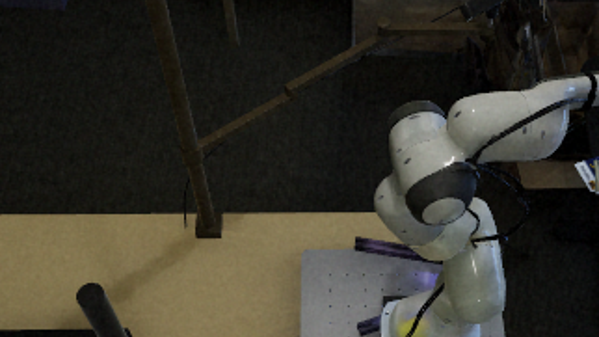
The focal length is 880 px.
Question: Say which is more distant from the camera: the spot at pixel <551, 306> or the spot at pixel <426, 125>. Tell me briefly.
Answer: the spot at pixel <551, 306>

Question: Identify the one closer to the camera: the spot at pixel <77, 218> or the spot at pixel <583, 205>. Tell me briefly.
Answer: The spot at pixel <77, 218> is closest.

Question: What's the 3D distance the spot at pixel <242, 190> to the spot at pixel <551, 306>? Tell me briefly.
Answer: Approximately 1.11 meters.

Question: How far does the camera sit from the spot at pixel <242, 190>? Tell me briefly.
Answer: It's 3.07 meters away.

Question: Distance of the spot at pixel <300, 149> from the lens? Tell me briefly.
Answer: The camera is 3.16 meters from the spot at pixel <300, 149>.

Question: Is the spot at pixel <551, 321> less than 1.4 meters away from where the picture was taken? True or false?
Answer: False

